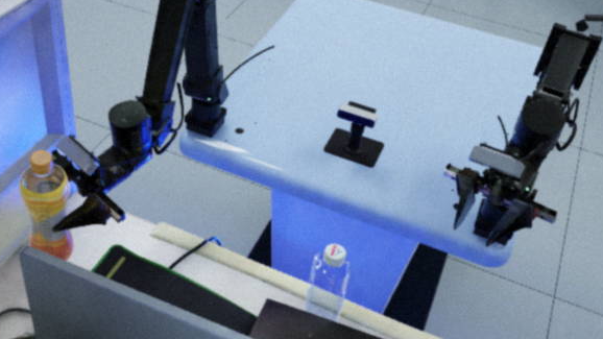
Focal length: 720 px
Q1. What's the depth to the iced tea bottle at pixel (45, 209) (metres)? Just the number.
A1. 1.01

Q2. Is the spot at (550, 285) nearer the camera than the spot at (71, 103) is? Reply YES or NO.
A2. NO

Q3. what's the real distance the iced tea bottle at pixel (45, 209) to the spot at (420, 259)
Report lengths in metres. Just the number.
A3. 1.35

